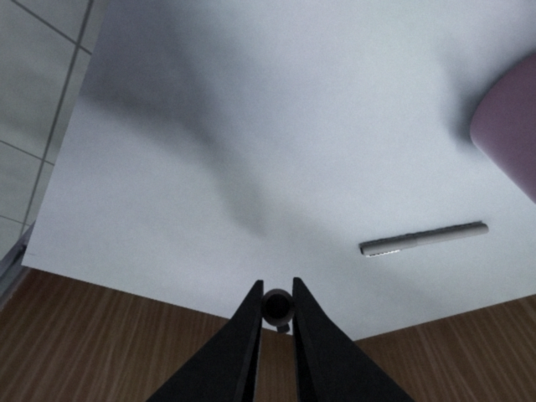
Prompt: Please report the left/right offset of the light grey pen at 473,231 from the gripper. A rough figure will do. Write numbers in words.
Response: Right by twenty-two centimetres.

Prompt: How far is the light grey pen at 473,231 in front of your fingers, counting only the direction they point? A rough figure will do. Write numbers in words.
Response: Sixteen centimetres.

